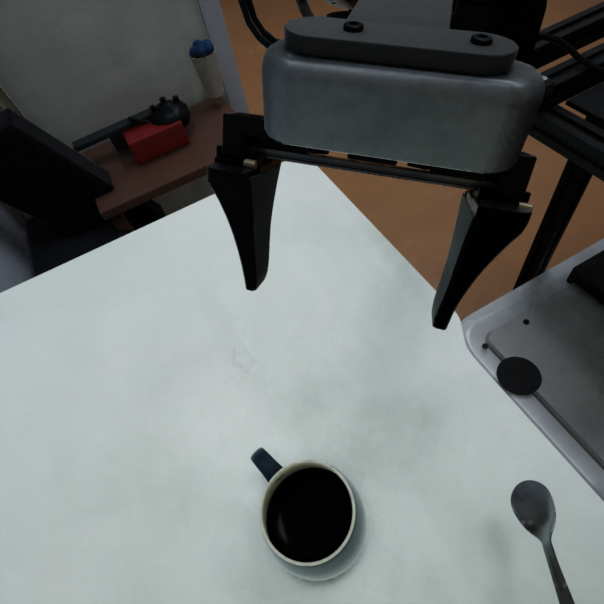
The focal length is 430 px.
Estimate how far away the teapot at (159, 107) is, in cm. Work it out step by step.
Physical size ≈ 6.8 cm
Edge pixels: (158, 125), (161, 96)
Apparent size = sqrt((161 - 158)^2 + (125 - 96)^2) = 29 px
Depth = focal length * physical size / apparent size = 430 * 6.8 / 29 = 100.8 cm
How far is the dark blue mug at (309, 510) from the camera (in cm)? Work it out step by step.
Physical size ≈ 8.5 cm
Edge pixels: (259, 518), (363, 503)
Apparent size = sqrt((363 - 259)^2 + (518 - 503)^2) = 105 px
Depth = focal length * physical size / apparent size = 430 * 8.5 / 105 = 34.8 cm
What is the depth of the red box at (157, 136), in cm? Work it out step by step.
Physical size ≈ 13.9 cm
Edge pixels: (130, 149), (183, 125)
Apparent size = sqrt((183 - 130)^2 + (149 - 125)^2) = 58 px
Depth = focal length * physical size / apparent size = 430 * 13.9 / 58 = 103.1 cm
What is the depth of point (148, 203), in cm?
116.4
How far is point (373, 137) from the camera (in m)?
0.13
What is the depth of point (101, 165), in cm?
111.2
